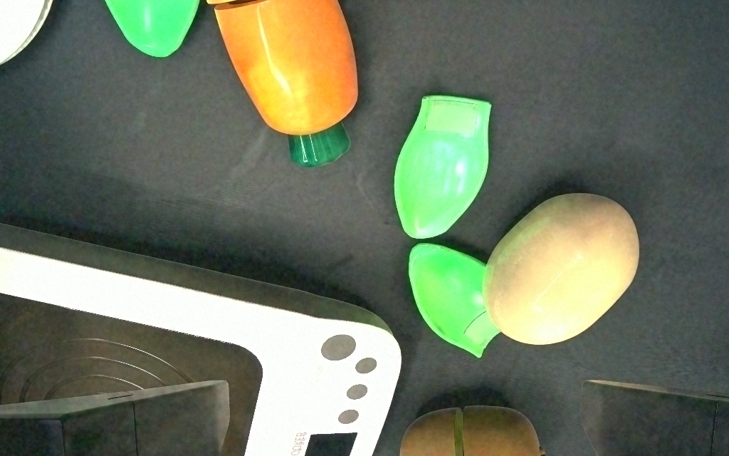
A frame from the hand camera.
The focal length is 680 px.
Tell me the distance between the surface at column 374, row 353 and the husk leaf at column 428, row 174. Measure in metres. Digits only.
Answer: 0.07
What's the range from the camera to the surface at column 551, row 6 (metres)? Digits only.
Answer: 0.22
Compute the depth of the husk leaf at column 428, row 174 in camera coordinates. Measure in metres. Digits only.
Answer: 0.25
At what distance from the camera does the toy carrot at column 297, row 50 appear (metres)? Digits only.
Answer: 0.19
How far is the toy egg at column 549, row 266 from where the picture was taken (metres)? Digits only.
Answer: 0.22
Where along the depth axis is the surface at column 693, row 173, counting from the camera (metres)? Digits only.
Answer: 0.24
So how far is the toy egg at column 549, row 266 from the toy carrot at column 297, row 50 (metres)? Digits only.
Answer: 0.11
